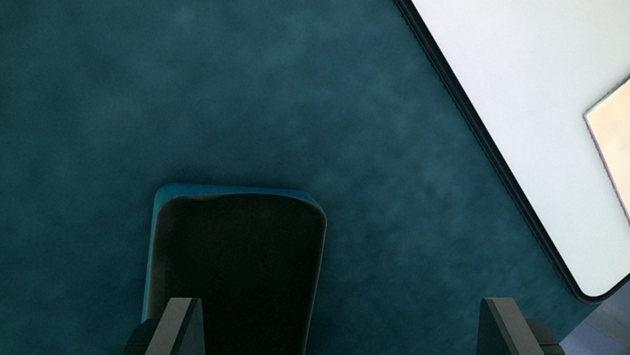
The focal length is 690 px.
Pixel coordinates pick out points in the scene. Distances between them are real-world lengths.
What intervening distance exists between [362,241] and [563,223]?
8.3 cm

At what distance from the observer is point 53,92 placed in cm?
19.9

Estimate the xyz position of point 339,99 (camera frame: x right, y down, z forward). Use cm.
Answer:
(0.8, -2.6, 22.8)

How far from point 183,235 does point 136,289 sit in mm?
41

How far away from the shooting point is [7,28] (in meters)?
0.190

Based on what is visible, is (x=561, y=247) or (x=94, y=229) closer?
(x=94, y=229)

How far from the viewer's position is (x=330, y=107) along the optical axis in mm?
228

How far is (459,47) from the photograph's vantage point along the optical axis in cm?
23.1

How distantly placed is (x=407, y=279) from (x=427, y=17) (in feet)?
0.319

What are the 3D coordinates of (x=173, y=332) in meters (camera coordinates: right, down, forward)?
(-0.030, 0.033, 0.149)

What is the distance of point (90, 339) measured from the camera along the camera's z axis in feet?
0.742

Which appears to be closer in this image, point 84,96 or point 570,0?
point 84,96

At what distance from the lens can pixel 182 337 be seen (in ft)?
0.480

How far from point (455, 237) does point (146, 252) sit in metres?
0.114

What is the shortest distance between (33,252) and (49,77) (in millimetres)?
54

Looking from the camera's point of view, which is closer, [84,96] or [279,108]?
[84,96]

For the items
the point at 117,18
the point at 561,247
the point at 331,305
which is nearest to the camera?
the point at 117,18

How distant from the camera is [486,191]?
25.9cm

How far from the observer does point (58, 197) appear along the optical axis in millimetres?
209

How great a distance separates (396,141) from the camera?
240 mm

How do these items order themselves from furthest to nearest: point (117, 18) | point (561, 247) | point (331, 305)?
point (561, 247) → point (331, 305) → point (117, 18)

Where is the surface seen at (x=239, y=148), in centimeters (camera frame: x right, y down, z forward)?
(-2.4, -0.9, 22.2)

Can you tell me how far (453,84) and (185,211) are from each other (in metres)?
0.100
